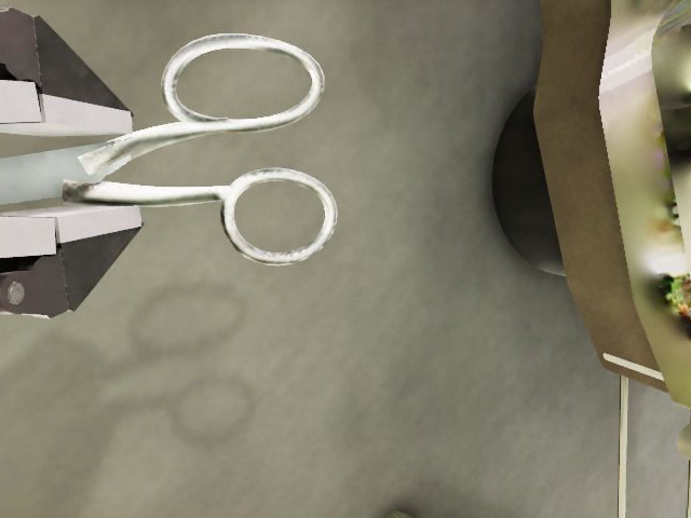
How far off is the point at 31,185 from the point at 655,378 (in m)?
0.250

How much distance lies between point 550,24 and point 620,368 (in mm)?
162

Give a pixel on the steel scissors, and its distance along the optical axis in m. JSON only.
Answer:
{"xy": [68, 174], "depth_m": 0.147}

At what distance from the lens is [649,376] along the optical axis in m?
0.232

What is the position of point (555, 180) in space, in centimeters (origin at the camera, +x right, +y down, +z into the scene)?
(9.4, -3.5, 23.1)

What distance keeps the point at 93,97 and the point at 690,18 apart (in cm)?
16.7

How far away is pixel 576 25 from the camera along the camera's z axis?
0.688ft

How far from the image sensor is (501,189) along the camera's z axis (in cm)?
27.3

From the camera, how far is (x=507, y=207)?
0.271 meters

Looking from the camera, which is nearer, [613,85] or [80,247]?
[80,247]

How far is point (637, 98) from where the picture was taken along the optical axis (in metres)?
0.177

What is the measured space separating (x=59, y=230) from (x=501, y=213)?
21.8cm

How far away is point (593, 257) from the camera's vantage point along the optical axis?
22.6 centimetres

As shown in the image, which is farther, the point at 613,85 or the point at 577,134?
the point at 577,134

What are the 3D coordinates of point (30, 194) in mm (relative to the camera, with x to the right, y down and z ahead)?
(-85, -17, 144)

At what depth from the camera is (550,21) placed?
0.222 metres

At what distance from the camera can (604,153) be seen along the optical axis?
20.2 centimetres

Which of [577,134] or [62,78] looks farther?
[577,134]
